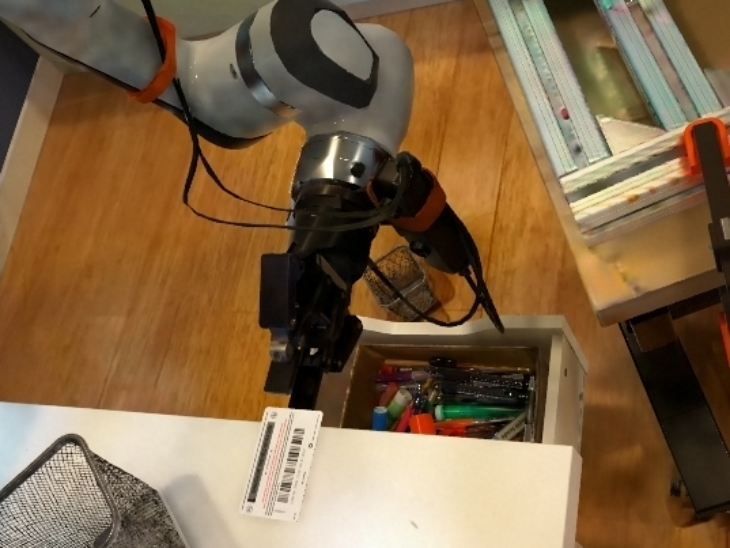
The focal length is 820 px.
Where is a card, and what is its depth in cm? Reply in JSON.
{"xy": [272, 487], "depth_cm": 62.8}
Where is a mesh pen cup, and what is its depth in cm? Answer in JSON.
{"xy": [426, 299], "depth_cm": 152.4}
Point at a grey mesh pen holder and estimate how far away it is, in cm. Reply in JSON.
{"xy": [161, 526], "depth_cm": 61.0}
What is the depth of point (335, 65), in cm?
66.6
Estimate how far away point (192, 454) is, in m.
0.674
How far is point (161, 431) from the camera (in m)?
0.697
